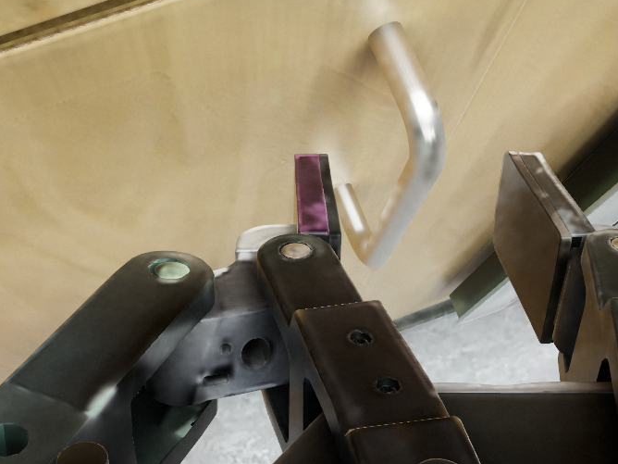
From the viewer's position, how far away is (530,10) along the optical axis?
213mm

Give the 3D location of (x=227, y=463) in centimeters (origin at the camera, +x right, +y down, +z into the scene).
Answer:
(-7.7, 21.7, 77.1)

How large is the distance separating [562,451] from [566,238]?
0.166ft

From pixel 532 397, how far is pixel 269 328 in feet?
0.133

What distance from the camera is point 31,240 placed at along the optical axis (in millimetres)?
217

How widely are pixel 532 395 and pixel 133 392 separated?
5.0 cm

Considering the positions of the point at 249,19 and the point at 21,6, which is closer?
the point at 21,6

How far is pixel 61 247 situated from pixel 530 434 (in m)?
0.165

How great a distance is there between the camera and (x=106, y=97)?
0.162 metres

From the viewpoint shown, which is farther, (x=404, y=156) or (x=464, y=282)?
(x=464, y=282)

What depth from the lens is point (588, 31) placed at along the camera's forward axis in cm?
24.2

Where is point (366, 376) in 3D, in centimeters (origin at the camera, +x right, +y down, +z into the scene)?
(0.7, 1.7, 9.5)

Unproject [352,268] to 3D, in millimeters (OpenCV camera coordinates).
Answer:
(21, 18, 415)

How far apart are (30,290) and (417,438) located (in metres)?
0.198

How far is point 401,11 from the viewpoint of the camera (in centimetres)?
17.7

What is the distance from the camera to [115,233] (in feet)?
0.778

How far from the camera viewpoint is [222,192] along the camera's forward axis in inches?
9.41

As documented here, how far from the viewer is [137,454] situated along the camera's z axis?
11.7 cm

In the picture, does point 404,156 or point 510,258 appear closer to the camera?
point 510,258

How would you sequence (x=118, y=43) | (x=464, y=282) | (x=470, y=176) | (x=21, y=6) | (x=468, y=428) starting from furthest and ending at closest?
1. (x=464, y=282)
2. (x=470, y=176)
3. (x=118, y=43)
4. (x=21, y=6)
5. (x=468, y=428)

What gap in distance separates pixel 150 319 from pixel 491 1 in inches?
4.66

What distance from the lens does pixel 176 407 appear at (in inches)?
4.97

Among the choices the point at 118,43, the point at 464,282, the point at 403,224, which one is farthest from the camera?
the point at 464,282
